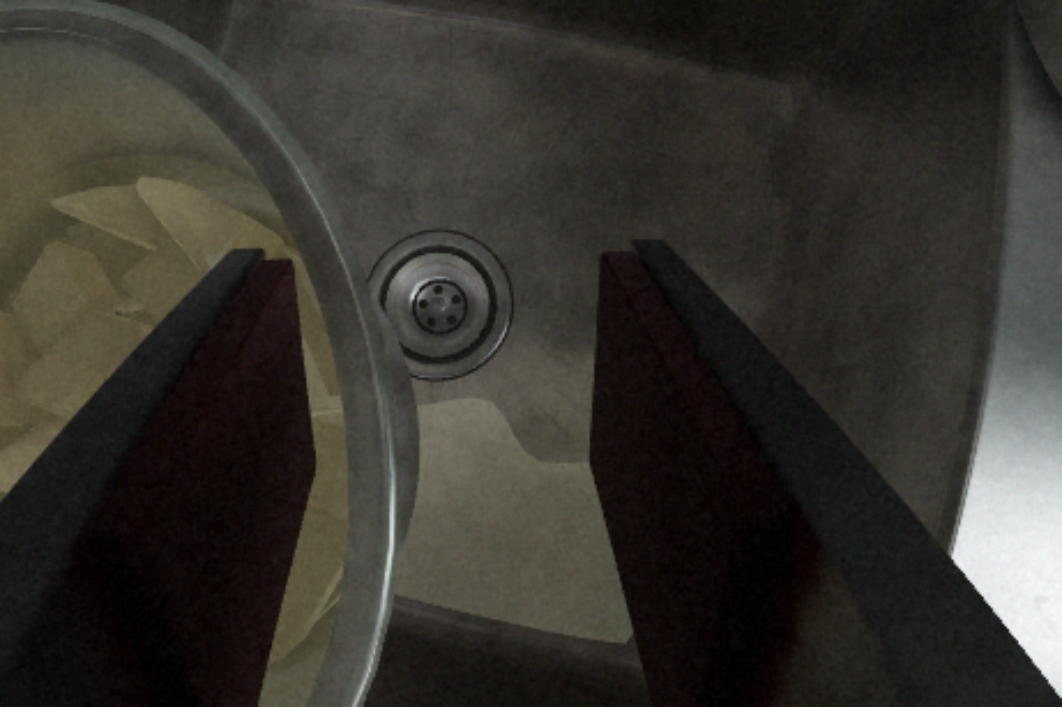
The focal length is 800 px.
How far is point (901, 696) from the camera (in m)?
0.025
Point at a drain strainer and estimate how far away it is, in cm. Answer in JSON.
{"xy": [436, 321], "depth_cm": 63.7}
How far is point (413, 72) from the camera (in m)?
0.632
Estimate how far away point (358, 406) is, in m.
0.113
